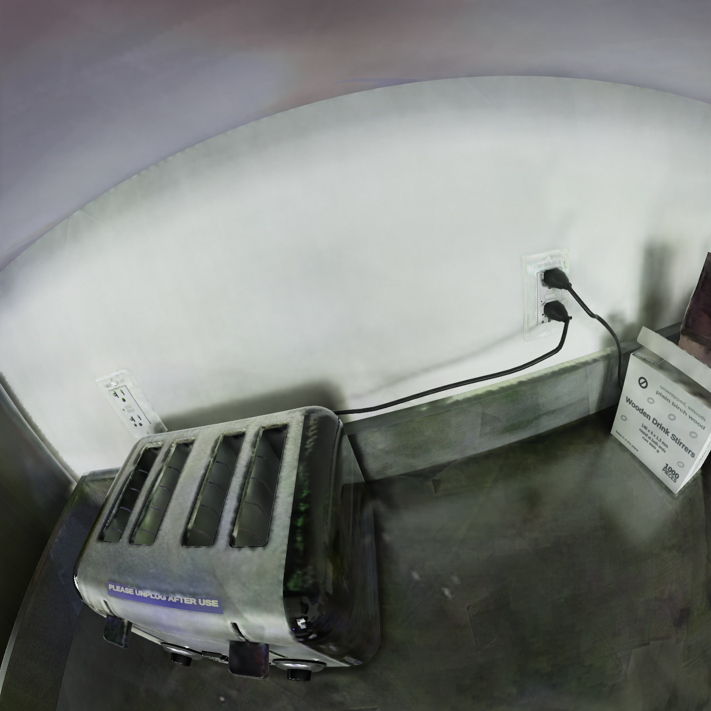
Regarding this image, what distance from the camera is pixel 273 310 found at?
360 millimetres

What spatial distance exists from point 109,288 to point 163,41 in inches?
13.29

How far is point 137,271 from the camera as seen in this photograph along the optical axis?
321 mm

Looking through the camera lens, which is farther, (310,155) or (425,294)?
(425,294)

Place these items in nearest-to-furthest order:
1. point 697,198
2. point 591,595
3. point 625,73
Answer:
point 625,73, point 591,595, point 697,198

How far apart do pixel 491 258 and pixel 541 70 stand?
0.209m

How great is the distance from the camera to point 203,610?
185 mm

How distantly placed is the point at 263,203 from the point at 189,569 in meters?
0.321

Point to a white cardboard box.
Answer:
(680, 384)

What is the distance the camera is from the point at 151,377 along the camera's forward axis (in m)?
0.391

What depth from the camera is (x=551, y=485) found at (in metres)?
0.381

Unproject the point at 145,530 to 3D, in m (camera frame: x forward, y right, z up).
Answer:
(0.259, -0.198, -0.165)

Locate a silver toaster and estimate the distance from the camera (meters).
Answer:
(247,560), 0.210 meters

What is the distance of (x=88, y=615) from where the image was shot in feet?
1.051

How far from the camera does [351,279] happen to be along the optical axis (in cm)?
34.8

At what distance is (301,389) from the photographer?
413 mm

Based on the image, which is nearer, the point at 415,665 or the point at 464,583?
the point at 415,665

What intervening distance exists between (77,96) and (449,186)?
30.9 cm

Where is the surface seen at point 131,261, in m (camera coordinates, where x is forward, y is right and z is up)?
(0.315, -0.242, 0.101)
